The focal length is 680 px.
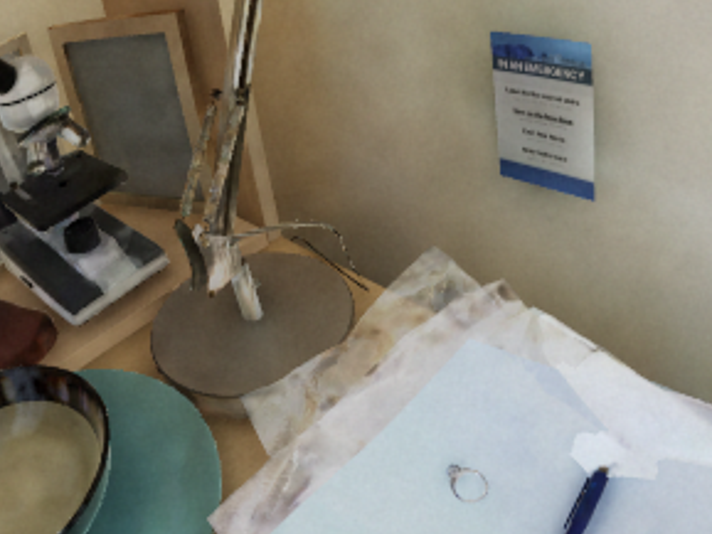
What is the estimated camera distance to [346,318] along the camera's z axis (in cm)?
53.8

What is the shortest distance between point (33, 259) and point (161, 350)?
0.198 metres

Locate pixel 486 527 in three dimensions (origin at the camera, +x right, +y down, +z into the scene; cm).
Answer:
(7.7, 15.4, 37.3)

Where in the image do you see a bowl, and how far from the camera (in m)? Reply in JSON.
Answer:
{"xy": [38, 439], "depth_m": 0.472}

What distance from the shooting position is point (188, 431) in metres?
0.475

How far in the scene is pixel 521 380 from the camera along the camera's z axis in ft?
1.434

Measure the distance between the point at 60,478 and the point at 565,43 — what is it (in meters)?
0.512

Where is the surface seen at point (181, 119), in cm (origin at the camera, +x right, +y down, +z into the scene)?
(-17.7, -15.1, 66.0)

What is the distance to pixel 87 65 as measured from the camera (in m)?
0.664

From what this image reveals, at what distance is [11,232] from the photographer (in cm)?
65.8

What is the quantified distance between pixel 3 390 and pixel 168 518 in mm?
175

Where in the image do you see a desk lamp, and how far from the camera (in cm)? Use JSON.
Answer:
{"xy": [210, 323], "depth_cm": 55.0}

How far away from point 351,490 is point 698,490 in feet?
0.686

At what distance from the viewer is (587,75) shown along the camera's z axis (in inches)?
20.04

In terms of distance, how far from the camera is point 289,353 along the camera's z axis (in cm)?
51.4

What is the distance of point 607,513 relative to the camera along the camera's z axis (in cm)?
37.1
